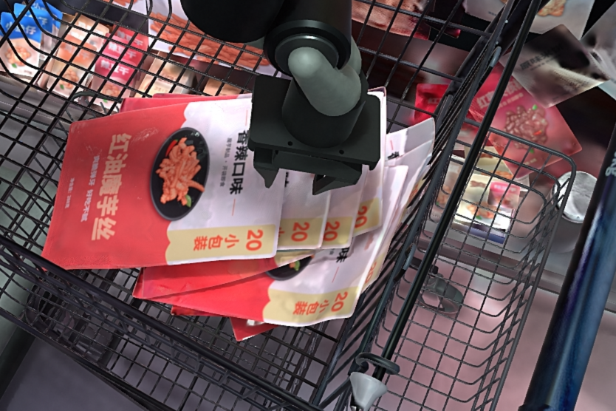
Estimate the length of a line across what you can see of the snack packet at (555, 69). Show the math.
Real span ≈ 11.3 cm
Edges: (529, 40), (578, 94)
Span in pixels = √((578 - 529)² + (94 - 40)²) = 73 px
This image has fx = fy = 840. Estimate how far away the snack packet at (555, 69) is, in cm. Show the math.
Depth = focal length × real span / span in pixels = 840 × 11.3 / 73 = 130.0 cm
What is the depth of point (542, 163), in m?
1.431
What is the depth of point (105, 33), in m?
1.569
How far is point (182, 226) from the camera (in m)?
0.805
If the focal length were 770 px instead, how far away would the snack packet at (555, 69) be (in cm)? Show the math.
Depth = focal length × real span / span in pixels = 770 × 11.3 / 73 = 119.2 cm
